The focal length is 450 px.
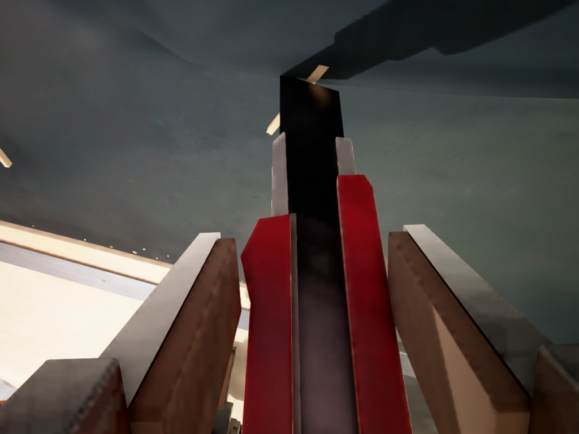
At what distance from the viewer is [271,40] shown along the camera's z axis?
0.118m

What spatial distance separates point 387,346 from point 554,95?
0.252 ft

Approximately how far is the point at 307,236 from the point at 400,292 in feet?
0.091

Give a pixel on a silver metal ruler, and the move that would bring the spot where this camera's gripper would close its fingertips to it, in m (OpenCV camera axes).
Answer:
[64,267], offset (-0.141, 0.020, 0.191)

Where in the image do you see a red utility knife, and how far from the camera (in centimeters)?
[338, 333], 8.3 centimeters

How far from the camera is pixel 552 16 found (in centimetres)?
9.1

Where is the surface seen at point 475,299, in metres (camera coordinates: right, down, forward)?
(0.022, 0.010, 0.054)

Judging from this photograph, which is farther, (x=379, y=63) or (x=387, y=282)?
(x=379, y=63)

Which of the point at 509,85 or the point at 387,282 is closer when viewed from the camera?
the point at 387,282

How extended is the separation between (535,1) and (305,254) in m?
0.067

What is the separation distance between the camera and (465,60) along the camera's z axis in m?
0.106

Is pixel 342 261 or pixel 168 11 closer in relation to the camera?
pixel 342 261

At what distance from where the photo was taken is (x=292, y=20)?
0.110 m

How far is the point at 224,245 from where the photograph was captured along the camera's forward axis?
0.256 ft

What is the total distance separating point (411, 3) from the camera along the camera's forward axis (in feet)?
0.318

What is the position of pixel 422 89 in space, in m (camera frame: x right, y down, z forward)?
(0.035, -0.033, 0.119)

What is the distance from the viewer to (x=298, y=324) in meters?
0.084

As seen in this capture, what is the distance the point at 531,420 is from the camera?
1.47 inches

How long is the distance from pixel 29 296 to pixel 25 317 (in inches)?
2.12
